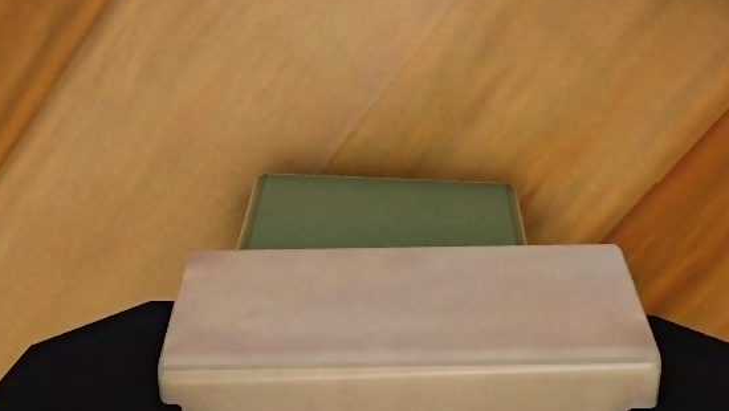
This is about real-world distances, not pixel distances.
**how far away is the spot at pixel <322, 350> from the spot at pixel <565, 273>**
1.8 cm

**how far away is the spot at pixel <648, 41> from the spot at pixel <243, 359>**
7.6 cm

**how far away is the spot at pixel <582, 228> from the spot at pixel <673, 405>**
7.0 cm

